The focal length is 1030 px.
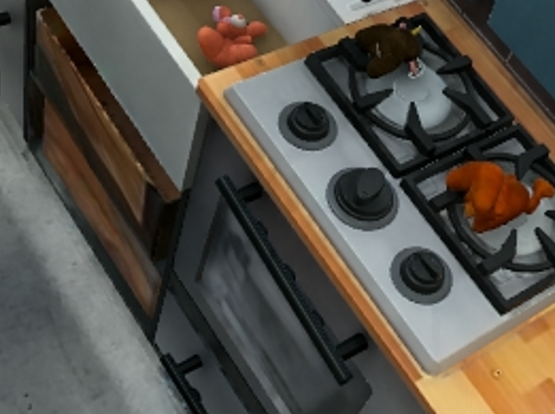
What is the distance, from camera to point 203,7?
3.457 feet

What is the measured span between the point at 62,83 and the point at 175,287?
26.8cm

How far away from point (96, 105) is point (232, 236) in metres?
0.243

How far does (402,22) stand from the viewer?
913 millimetres

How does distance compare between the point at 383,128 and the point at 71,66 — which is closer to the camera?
the point at 383,128

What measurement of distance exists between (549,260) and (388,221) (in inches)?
5.27

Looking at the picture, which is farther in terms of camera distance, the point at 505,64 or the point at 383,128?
the point at 505,64

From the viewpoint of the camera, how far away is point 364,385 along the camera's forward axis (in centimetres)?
88.9

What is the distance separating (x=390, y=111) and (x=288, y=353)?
268mm

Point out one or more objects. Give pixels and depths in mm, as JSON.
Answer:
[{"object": "orange brown plush toy", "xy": [479, 177], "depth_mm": 786}, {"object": "stove knob", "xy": [305, 124], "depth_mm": 832}, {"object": "pink plush toy", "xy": [232, 28], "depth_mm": 998}, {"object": "dark brown plush toy", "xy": [400, 45], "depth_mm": 858}]

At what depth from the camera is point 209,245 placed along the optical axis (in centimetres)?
104.8

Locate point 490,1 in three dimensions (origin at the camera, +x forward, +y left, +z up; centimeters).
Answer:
(94.0, -19.8, 19.2)

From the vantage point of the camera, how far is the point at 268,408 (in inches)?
41.76

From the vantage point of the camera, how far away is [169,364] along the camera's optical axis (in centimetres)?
116.2

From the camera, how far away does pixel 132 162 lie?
1.103m

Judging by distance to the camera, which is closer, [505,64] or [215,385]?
[505,64]

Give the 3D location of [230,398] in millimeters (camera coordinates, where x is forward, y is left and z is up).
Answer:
(1140, 50, -208)

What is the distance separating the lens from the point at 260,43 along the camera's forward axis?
40.98 inches
